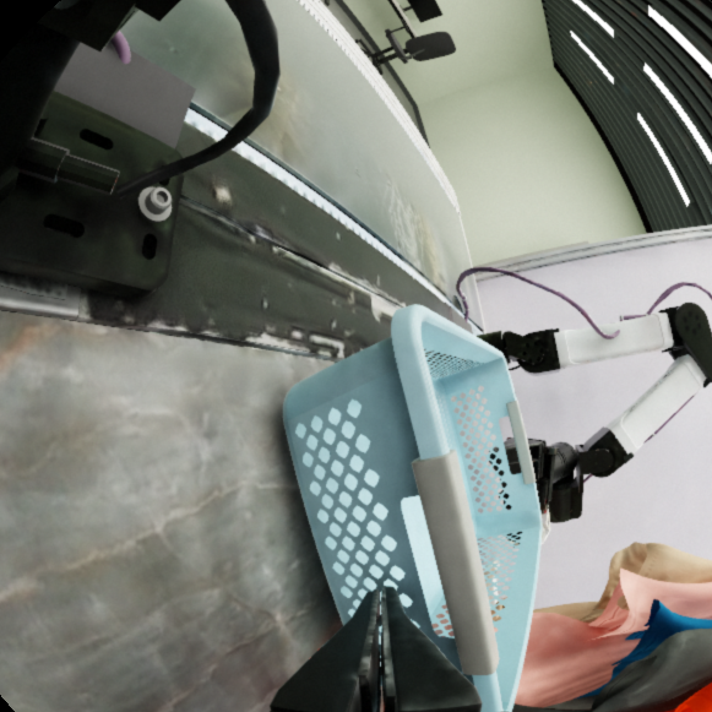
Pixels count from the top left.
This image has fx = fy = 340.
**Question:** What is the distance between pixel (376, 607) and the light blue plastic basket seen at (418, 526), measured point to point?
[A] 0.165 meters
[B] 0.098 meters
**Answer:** A

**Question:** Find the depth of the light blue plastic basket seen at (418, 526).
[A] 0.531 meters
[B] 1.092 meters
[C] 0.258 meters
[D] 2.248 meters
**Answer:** C

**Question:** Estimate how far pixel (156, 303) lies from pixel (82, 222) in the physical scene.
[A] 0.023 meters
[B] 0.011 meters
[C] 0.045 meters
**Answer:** C

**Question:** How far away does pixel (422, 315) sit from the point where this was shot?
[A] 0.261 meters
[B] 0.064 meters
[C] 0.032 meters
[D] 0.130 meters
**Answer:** D

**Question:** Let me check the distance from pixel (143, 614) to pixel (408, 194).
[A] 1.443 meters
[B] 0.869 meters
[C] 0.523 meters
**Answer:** C

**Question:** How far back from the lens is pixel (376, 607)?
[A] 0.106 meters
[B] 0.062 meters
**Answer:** A

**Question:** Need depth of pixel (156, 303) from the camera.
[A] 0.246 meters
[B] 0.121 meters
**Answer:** B

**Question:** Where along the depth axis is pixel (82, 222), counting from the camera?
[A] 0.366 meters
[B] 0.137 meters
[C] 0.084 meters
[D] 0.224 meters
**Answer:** C

